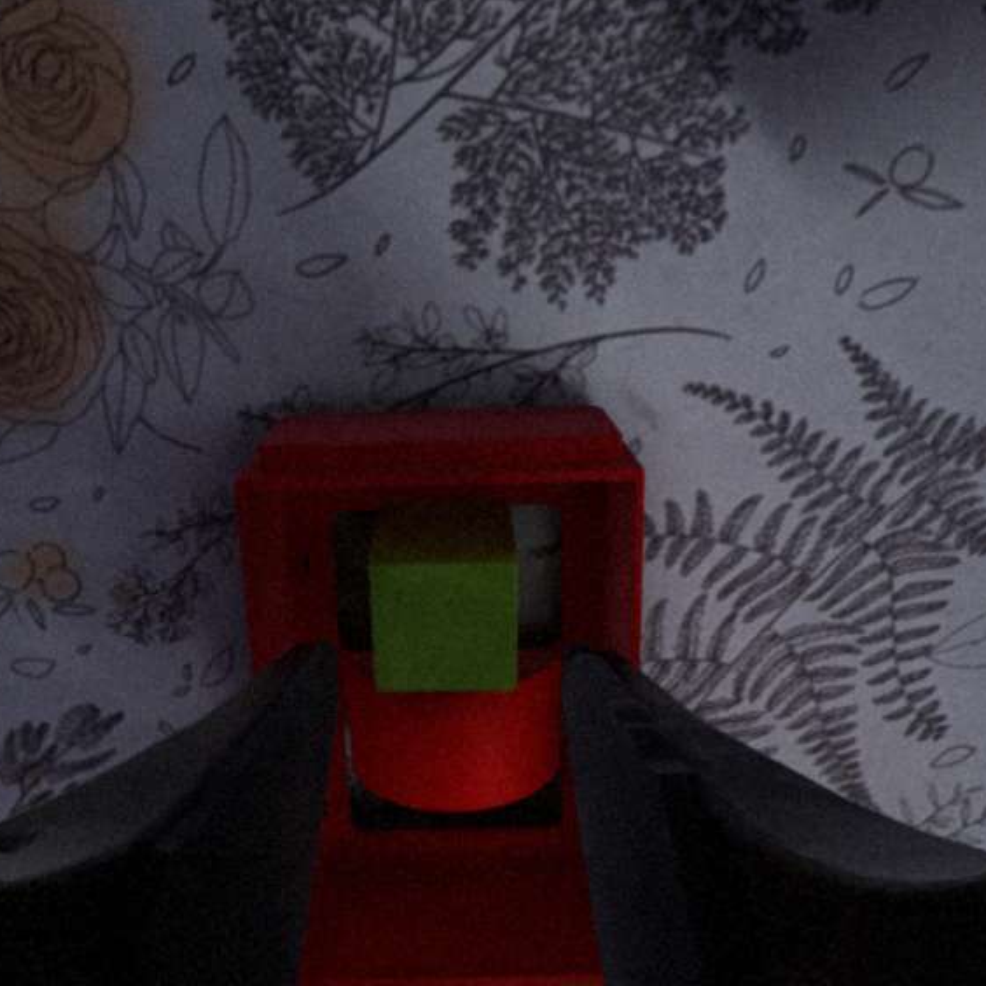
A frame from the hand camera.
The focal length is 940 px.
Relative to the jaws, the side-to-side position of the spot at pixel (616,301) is 2.9 cm right.
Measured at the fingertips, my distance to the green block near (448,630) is 1.9 cm.
